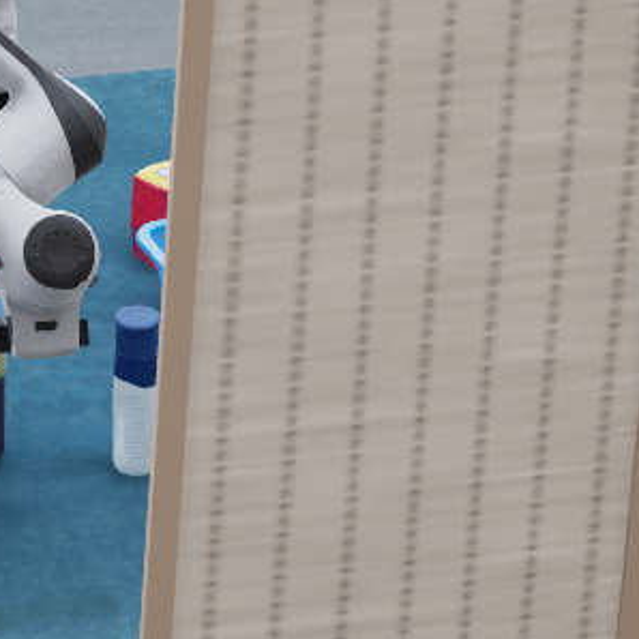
Which object, the spot at pixel (48, 95) or the spot at pixel (372, 65), has more distance to the camera? Answer in JSON.

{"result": "spot at pixel (48, 95)"}

Estimate the distance that separates the spot at pixel (327, 189) and the spot at pixel (48, 95). [centimetres] Answer in JSON.

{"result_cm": 60}

How far from the camera would you say the spot at pixel (327, 189) is? [centimetres] Answer in JSON.

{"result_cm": 321}

How far off is the spot at pixel (275, 532) from whoever took this picture? [centimetres] Answer in JSON.

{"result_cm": 336}

I'm wondering how far the spot at pixel (275, 532) is from the spot at pixel (372, 65). [centimetres] Answer in JSON.

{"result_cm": 43}

Please determine how far apart the spot at pixel (211, 273) and the spot at pixel (241, 423) are. [centimetres] Answer in JSON.

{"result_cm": 15}

